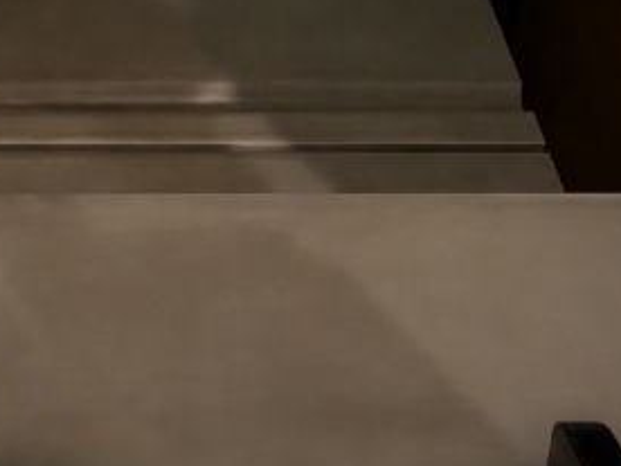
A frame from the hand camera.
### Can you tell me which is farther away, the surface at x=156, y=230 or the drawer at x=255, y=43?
The drawer at x=255, y=43.

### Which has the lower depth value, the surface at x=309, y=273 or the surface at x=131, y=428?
The surface at x=131, y=428.

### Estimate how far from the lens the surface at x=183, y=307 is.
16.1 cm.

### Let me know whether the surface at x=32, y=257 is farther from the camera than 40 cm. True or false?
False.

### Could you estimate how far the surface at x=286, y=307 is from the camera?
16.2 cm.

